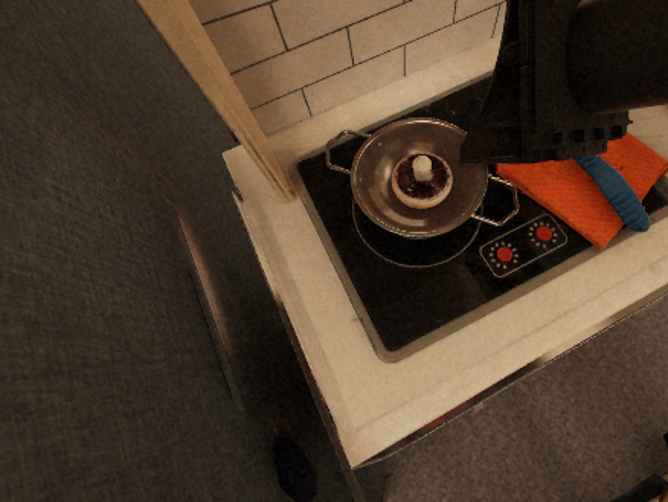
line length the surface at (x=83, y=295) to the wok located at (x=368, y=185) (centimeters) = 19
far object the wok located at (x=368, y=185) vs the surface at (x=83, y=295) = wok located at (x=368, y=185)
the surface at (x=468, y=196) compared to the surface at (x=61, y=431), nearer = surface at (x=61, y=431)
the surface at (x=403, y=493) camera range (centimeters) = 77
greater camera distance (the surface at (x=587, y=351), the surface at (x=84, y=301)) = surface at (x=587, y=351)
